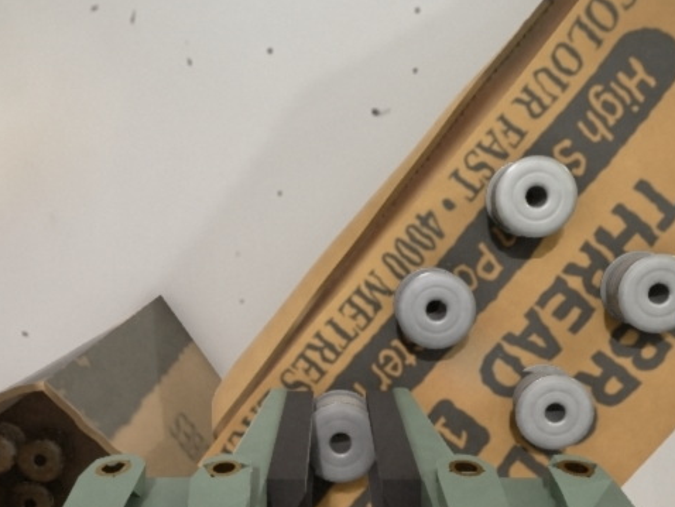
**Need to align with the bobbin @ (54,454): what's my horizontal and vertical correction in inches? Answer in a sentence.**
The end effector points straight at the bobbin @ (54,454) after shifting 5.2 inches to the left and 2.0 inches down.

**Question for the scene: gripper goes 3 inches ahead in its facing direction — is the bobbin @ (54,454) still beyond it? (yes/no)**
Yes

